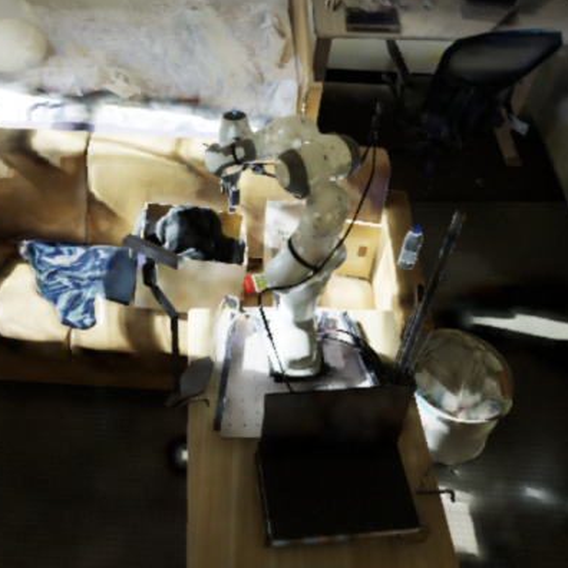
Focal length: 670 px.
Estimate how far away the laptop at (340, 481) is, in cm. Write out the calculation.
True size: about 36.4 cm
Edge pixels: (334, 388), (344, 537)
Size in pixels = sqrt((344 - 334)^2 + (537 - 388)^2) = 149 px
Depth = focal length * true size / size in pixels = 670 * 36.4 / 149 = 163.7 cm
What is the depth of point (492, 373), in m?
2.63
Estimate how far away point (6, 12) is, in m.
3.45
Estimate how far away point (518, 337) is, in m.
3.08
